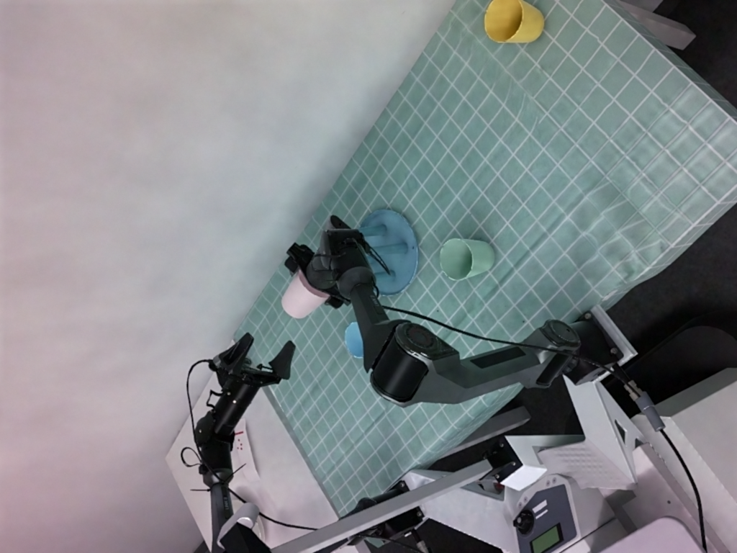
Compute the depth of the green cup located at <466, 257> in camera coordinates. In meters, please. about 1.38 m
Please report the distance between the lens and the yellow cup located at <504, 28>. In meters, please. about 1.25 m
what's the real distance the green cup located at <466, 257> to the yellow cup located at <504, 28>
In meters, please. about 0.41 m
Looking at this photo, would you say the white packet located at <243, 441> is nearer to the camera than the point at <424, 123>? no
